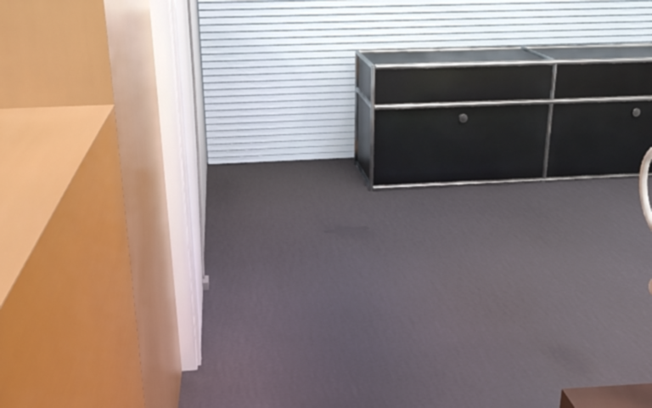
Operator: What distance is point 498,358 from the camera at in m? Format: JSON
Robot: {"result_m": 1.92}
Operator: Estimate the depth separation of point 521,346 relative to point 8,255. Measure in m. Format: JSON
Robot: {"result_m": 1.41}
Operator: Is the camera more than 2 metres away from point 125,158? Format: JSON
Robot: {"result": false}
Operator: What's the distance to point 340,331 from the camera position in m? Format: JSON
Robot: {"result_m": 2.05}
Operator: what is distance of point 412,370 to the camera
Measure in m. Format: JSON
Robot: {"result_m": 1.87}
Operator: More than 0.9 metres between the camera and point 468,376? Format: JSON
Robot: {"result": true}
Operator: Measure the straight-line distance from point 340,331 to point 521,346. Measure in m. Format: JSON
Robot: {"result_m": 0.47}
